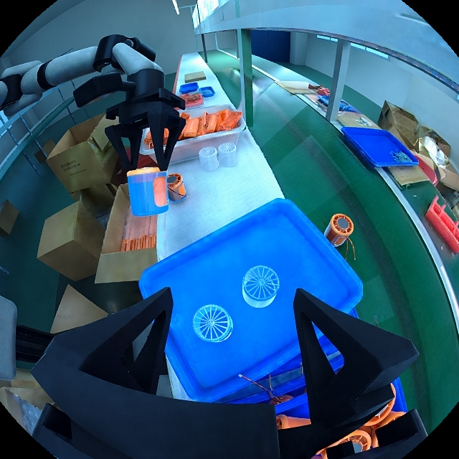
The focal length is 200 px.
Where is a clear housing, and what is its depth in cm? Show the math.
Pixel: (262, 303)
Edges: (242, 286), (279, 286)
Apparent span = 279 - 242 = 37 px
Real span ≈ 5.3 cm
Distance = focal length * real span / apparent span = 200 * 5.3 / 37 = 28.6 cm
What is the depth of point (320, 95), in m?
0.941
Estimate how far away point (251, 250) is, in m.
0.363
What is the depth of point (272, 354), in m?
0.260
